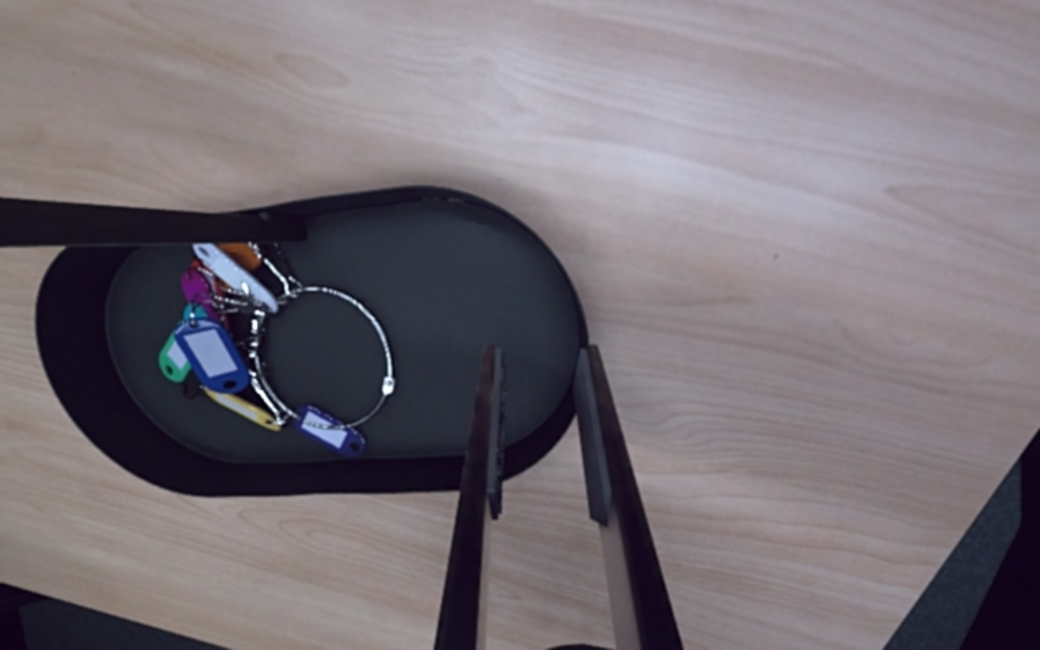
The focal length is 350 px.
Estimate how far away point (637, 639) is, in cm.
7.0
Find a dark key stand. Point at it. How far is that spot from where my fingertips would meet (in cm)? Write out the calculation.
Where the fingertips would meet: pixel (540, 368), depth ≈ 13.2 cm
Dark key stand: pixel (493, 279), depth ≈ 18.3 cm
Forward = object depth - fingertip depth = 18.3 - 13.2 = 5.1 cm
Right of the fingertips ≈ -2.2 cm
Down from the fingertips ≈ -4.0 cm
Total distance = √(forward² + right² + down²) = √(5.1² + (-2.2)² + (-4.0)²) = 6.8 cm
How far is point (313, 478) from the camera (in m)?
0.21
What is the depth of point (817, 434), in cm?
18.9
